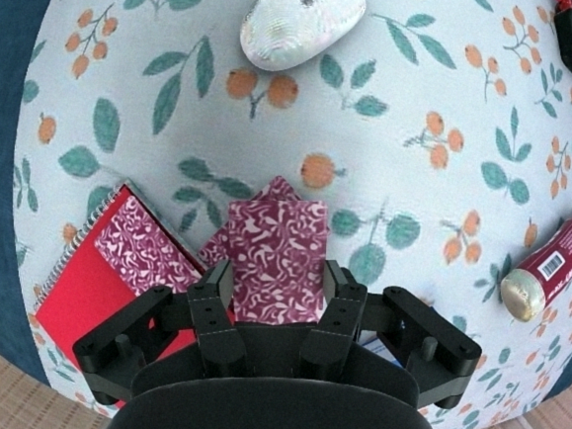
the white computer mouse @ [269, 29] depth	14.3 centimetres
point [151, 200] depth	19.0 centimetres
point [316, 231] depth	15.9 centimetres
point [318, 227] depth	15.8 centimetres
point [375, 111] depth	18.1 centimetres
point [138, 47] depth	16.4 centimetres
